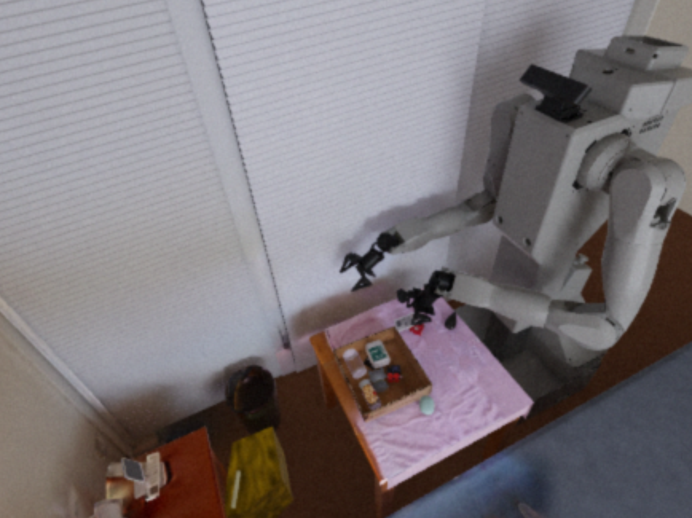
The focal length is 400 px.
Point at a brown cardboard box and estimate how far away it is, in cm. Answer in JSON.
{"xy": [391, 338], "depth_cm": 152.3}
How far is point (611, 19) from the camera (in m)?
1.54
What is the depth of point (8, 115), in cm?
94.9
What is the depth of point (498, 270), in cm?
151.5
